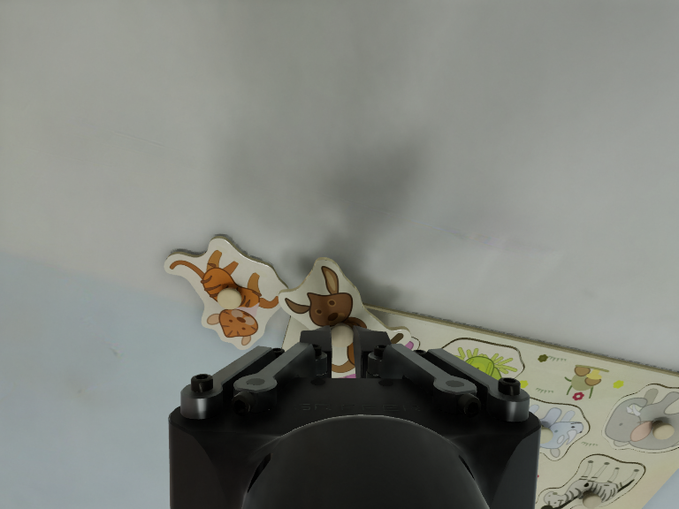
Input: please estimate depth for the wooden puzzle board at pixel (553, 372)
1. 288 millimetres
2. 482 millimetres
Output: 1
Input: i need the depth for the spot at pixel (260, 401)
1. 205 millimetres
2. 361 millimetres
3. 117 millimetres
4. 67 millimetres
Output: 3
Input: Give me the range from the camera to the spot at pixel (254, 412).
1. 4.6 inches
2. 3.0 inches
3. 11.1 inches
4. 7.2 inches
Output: 1
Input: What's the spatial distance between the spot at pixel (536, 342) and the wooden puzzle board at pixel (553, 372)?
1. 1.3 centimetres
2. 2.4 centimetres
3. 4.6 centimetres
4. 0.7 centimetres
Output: 2
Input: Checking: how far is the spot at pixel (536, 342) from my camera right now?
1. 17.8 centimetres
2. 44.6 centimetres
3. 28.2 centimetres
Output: 3
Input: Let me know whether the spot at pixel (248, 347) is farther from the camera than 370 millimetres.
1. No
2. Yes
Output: 1
